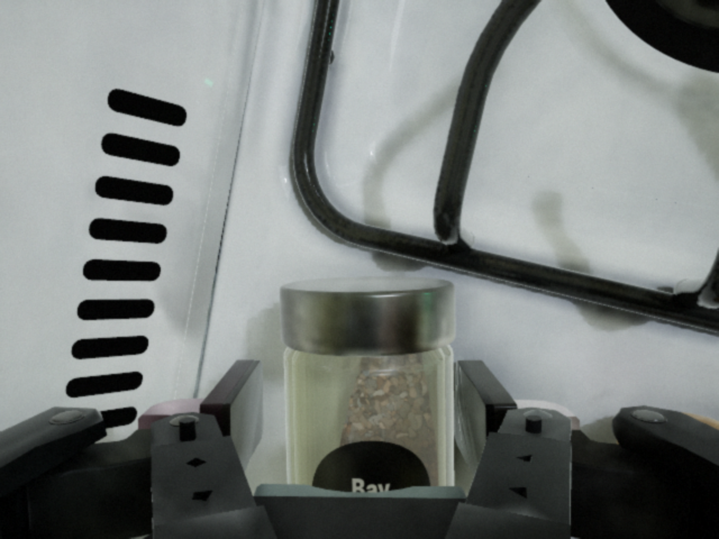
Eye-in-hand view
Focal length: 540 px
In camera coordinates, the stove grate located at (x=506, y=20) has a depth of 11.3 centimetres.
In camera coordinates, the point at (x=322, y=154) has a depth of 17.1 centimetres.
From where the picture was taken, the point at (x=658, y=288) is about 13.9 centimetres away.
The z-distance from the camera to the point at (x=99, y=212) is 13.7 centimetres.
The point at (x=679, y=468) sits 8.5 centimetres from the camera.
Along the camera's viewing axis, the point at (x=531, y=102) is 16.2 centimetres out.
